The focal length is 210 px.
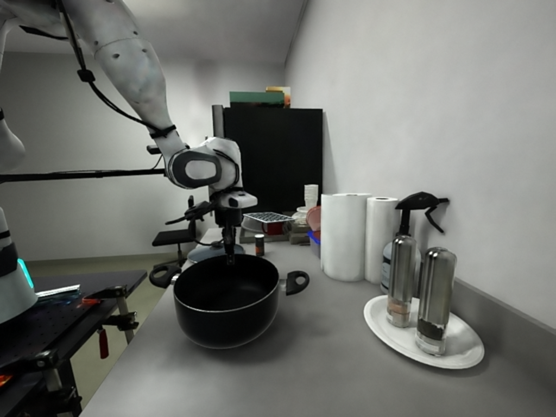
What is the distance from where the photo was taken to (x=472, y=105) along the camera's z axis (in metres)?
0.49

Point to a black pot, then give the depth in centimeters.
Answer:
[227, 296], 60.4 centimeters

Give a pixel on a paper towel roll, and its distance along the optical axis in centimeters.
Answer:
(335, 237), 71.6 centimeters

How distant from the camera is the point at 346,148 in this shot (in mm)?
1137

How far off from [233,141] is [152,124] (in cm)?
20.2

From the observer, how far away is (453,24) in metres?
0.53

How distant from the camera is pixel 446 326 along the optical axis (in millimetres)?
420

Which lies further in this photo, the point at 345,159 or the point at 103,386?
the point at 345,159

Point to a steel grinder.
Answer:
(431, 340)

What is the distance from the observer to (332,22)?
49.49 inches

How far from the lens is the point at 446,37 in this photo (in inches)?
21.43

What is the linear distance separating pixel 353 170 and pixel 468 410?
35.38 inches

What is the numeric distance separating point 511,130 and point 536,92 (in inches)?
2.59

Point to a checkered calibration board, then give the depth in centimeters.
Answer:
[269,218], 120.4 centimeters

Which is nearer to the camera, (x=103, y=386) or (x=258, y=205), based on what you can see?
(x=103, y=386)

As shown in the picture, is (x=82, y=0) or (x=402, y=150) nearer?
(x=82, y=0)

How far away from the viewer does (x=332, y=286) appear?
0.69 metres

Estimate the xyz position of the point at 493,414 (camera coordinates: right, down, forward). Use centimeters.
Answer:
(33.5, 31.9, 33.2)

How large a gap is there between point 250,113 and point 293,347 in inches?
51.59

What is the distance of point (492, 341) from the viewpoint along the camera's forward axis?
450 mm

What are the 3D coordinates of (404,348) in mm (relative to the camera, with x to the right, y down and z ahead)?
(254, 281, 428)
